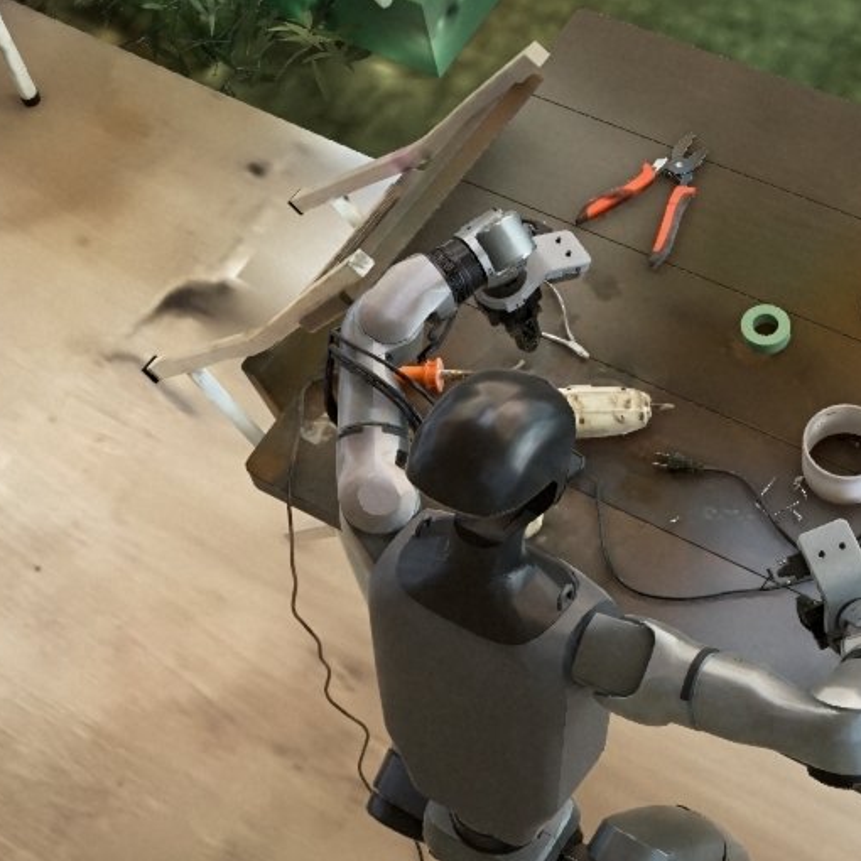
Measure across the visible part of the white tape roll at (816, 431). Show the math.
Real size ≈ 10.0 cm
Edges: (846, 405), (846, 504)
Size in the image = 504 - 405 = 99 px
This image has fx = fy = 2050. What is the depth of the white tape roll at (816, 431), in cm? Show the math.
Distance = focal length × real size / size in the image = 2050 × 10.0 / 99 = 207.1 cm
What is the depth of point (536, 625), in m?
1.69
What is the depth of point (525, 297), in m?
2.06
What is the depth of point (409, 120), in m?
3.64
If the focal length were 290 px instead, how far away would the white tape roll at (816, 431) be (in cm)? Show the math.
Distance = focal length × real size / size in the image = 290 × 10.0 / 99 = 29.3 cm
